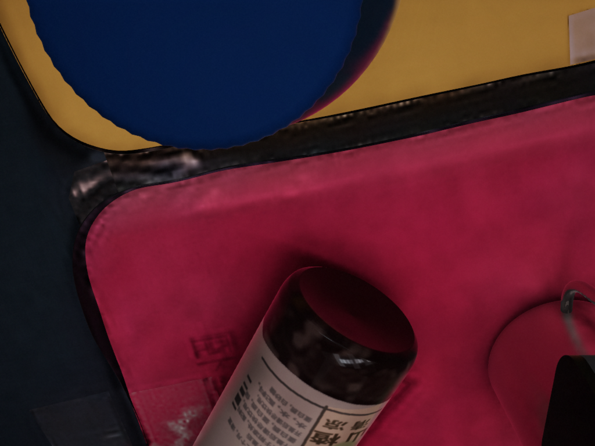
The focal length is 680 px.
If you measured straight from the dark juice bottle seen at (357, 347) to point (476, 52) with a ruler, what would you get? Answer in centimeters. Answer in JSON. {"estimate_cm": 13.3}
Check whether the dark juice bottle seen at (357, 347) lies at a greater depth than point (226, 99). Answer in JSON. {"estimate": true}
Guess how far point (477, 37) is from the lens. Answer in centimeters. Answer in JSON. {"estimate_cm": 28.4}
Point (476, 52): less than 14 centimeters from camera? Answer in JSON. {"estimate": false}
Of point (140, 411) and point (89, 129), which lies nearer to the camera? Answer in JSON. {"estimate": "point (89, 129)"}
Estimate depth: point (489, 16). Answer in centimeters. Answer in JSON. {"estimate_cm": 28.1}
